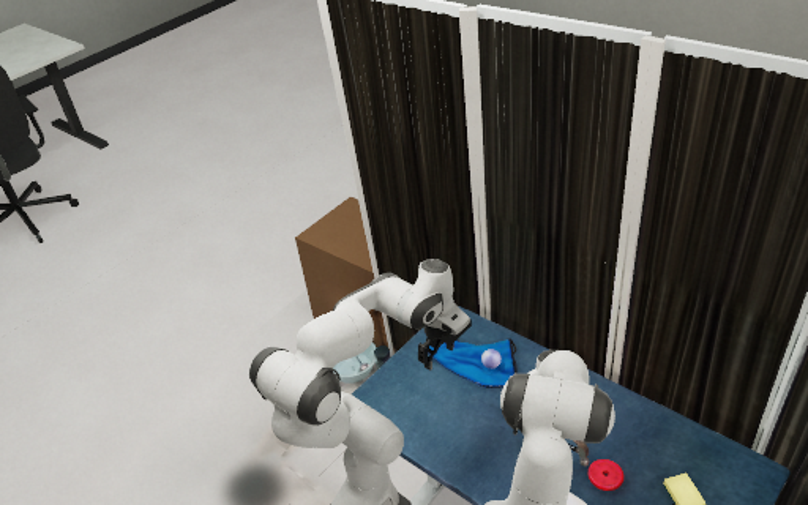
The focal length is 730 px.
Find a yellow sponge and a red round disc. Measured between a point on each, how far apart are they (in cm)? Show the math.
Yellow sponge: at (680, 491), depth ≈ 195.6 cm
Red round disc: at (614, 474), depth ≈ 202.6 cm
Gap in the image plane ≈ 15.9 cm
Depth gap = 202.6 − 195.6 = 7.0 cm
Straight-line distance = √(gap in the image plane² + depth gap²) = √(15.9² + 7.0²) = 17.4 cm
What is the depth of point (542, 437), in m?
1.391
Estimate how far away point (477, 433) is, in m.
2.188
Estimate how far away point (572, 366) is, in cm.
148.4
